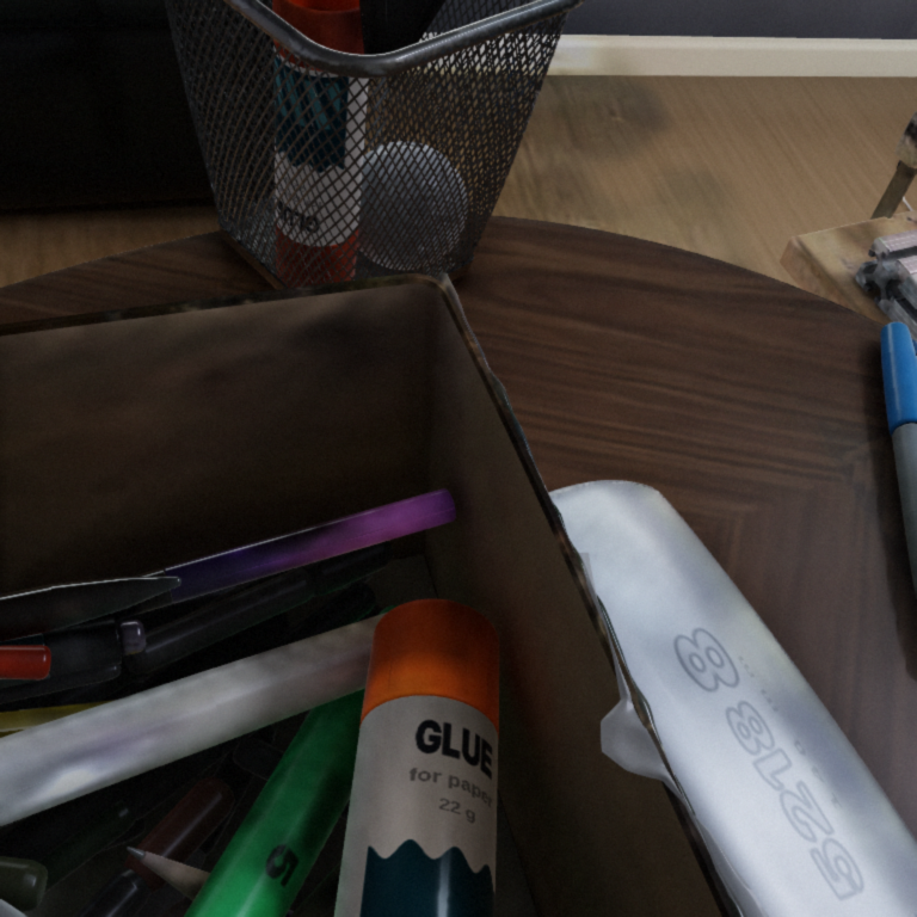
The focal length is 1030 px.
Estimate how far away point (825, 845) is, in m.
0.224
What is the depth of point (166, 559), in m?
0.253
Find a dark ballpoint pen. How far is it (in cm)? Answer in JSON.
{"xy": [128, 637], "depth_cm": 19.8}
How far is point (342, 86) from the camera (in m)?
0.283
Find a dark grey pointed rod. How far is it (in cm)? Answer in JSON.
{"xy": [94, 602], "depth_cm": 19.2}
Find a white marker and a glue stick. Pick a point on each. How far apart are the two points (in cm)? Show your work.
White marker: at (60, 769), depth ~ 18.2 cm
Glue stick: at (411, 818), depth ~ 17.2 cm
Gap across the image ~ 6.3 cm
Depth gap = 18.2 - 17.2 = 1.0 cm
Distance = sqrt(gap across the image**2 + depth gap**2) = sqrt(6.3**2 + 1.0**2) = 6.4 cm
